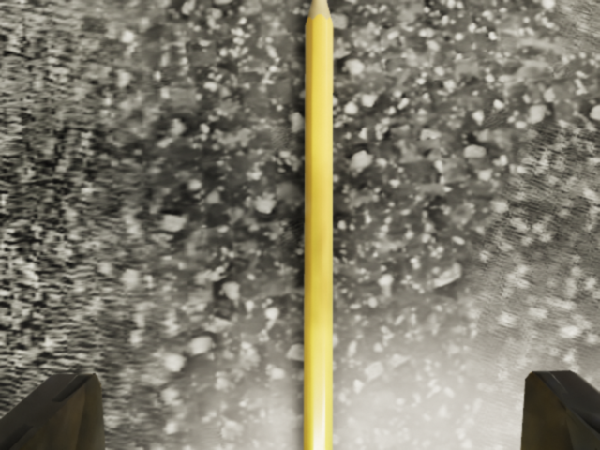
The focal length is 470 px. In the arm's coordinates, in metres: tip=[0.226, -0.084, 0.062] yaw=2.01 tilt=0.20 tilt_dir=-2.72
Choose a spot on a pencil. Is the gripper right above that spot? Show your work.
Pencil: pixel (321, 117)
Where the gripper would land: (308, 361)
Error right in the image ≈ 0.003 m
Error up in the image ≈ 0.064 m
Image right, in the arm's axes = (cos(yaw), sin(yaw)) = (cos(2.01), sin(2.01)) = (-0.425, 0.905)
Image up, in the arm's axes = (-sin(yaw), cos(yaw)) = (-0.905, -0.425)
Move = error right × image right + error up × image up = 0.003 × (-0.425, 0.905) + 0.064 × (-0.905, -0.425) = (-0.059, -0.024) m
New position = tip + move = (0.226, -0.084) + (-0.059, -0.024) = (0.167, -0.108) m
Length of the move = √((-0.059)² + (-0.024)²) = 0.064 m
Lined up (within 0.02 m)? 0.064 ≥ 0.02, so no
